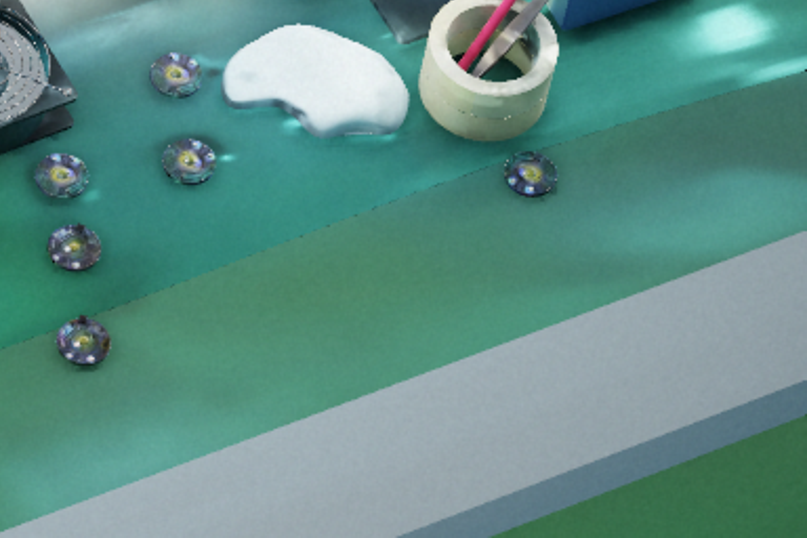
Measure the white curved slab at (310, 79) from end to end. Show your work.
Real size ≈ 13.8 cm
Endpoints: (235, 54), (405, 112)
Size in pixels = √((405 - 235)² + (112 - 54)²) = 180 px
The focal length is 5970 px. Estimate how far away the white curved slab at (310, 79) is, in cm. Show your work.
Depth = focal length × real size / size in pixels = 5970 × 13.8 / 180 = 457.7 cm
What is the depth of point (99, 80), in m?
4.563
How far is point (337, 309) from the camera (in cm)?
445.6
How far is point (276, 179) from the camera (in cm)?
452.1
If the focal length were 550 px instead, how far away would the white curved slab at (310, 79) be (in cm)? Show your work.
Depth = focal length × real size / size in pixels = 550 × 13.8 / 180 = 42.2 cm
